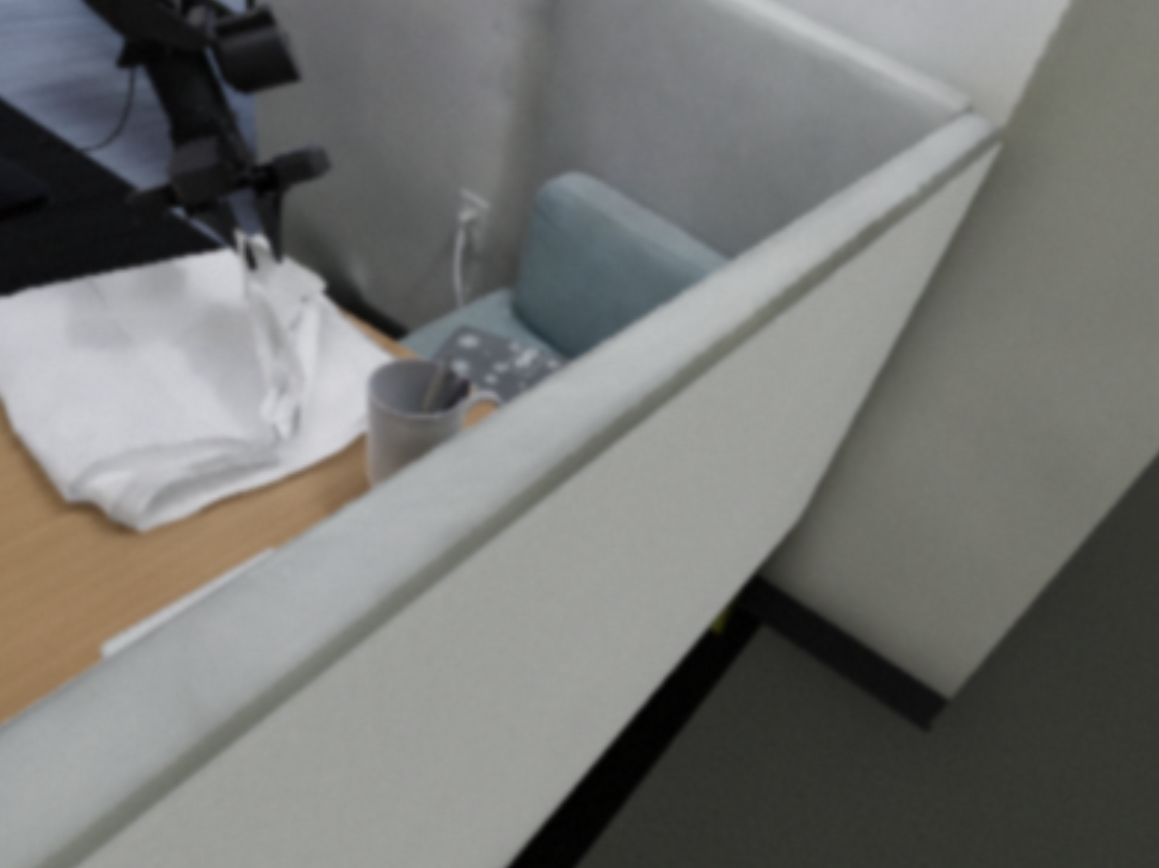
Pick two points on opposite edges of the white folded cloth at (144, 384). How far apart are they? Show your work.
True size ≈ 35.2 cm
Opposite edges: (14, 432), (340, 313)
Apparent size = √((340 − 14)² + (432 − 313)²) = 347 px
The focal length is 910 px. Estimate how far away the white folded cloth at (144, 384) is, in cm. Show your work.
Depth = focal length × true size / apparent size = 910 × 35.2 / 347 = 92.3 cm
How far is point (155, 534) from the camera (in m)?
0.795
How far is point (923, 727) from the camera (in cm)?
181.6
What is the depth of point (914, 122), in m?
1.212
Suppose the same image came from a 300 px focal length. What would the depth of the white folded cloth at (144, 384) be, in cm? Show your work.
Depth = focal length × true size / apparent size = 300 × 35.2 / 347 = 30.4 cm
